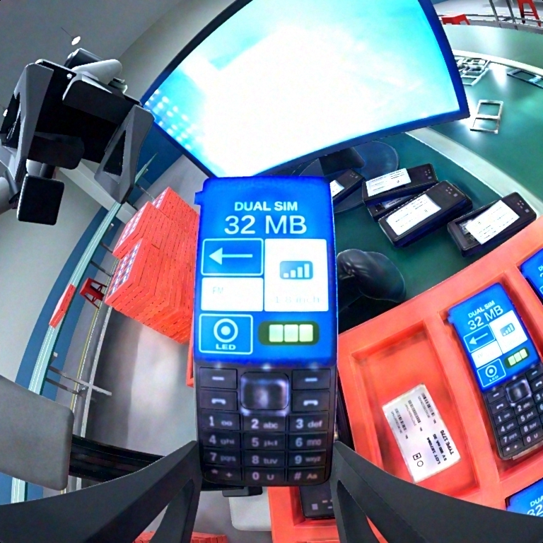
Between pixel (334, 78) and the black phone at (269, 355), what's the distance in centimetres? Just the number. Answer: 34.0
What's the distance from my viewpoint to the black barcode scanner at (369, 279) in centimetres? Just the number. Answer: 23.8
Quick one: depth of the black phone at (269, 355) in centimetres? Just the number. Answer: 8.0
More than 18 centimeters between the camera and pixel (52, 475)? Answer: yep
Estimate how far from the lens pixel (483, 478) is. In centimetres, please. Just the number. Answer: 8.0
